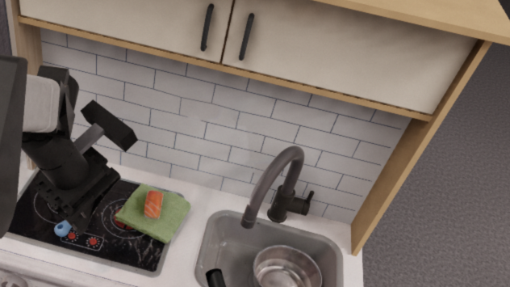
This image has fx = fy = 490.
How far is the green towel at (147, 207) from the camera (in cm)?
91.1
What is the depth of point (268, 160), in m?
0.860
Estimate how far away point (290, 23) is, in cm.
62.3
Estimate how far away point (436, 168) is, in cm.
215.2
